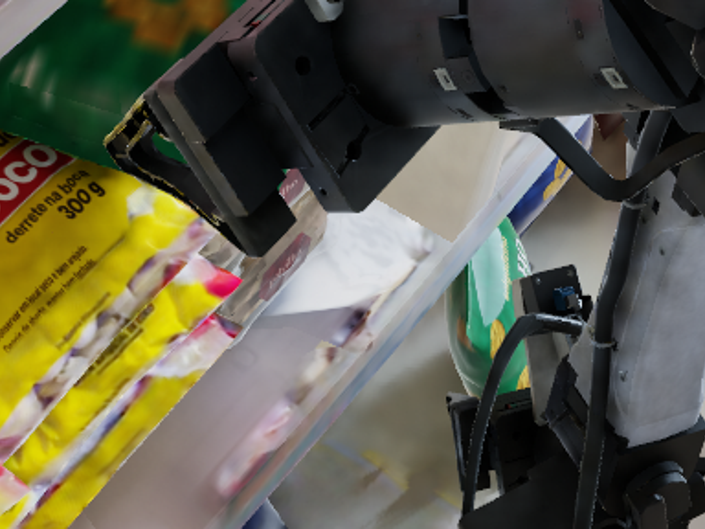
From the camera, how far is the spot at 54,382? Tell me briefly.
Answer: Somewhere near 728 mm.
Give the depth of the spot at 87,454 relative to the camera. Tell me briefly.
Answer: About 810 mm from the camera.
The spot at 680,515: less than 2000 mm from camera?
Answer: Yes
